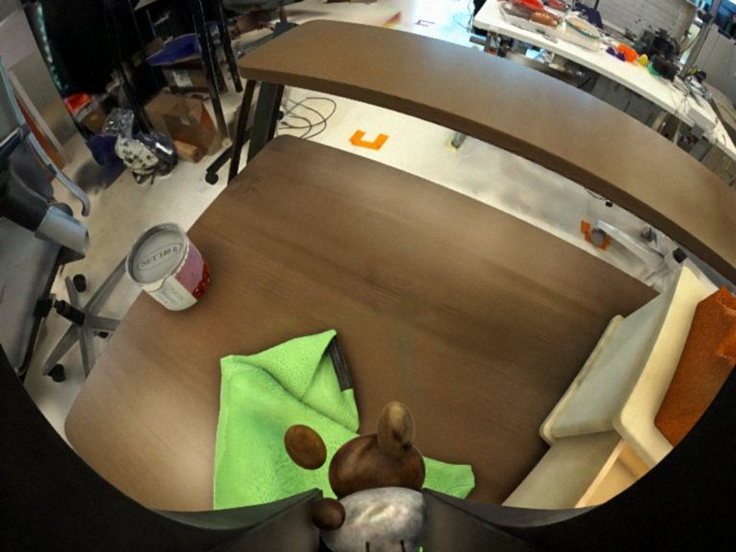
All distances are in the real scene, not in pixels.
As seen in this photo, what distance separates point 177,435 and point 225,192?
0.26m

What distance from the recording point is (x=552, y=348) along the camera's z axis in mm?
266

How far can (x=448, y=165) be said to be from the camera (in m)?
1.34

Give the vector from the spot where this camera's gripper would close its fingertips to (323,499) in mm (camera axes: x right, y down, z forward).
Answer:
(-12, -12, -16)

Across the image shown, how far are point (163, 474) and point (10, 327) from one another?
2.154ft

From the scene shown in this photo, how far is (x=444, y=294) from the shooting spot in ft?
0.96

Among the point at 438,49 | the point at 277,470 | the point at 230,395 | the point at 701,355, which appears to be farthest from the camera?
the point at 438,49

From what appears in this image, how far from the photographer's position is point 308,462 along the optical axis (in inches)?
3.44

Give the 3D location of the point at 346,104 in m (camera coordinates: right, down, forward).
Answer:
(-0.110, -0.869, 1.549)

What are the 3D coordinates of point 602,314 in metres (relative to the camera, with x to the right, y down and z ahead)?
(0.237, 0.039, 0.280)

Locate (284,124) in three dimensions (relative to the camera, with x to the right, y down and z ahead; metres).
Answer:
(-0.408, -0.739, 1.482)

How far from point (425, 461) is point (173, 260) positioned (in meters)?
0.26

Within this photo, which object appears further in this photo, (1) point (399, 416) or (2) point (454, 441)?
(2) point (454, 441)

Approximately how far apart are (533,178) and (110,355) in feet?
5.06

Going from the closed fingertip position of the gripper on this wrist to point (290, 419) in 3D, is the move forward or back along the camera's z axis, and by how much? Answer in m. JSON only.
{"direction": "forward", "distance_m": 0.141}

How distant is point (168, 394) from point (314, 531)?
0.785 ft

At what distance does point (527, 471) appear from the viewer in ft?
0.71

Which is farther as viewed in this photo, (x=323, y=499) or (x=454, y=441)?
(x=454, y=441)

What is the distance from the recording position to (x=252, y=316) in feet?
0.93

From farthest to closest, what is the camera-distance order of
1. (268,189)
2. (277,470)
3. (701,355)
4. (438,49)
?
1. (268,189)
2. (438,49)
3. (277,470)
4. (701,355)

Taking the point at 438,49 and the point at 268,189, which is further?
the point at 268,189

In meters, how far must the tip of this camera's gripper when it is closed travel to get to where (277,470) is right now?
0.14

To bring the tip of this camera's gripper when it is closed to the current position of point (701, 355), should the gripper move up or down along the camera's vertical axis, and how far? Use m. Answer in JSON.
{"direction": "up", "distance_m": 0.027}

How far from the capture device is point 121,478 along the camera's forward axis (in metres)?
0.20

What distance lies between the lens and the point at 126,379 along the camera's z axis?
0.822ft

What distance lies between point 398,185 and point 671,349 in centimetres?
29.9

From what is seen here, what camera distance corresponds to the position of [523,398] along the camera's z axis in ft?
0.81
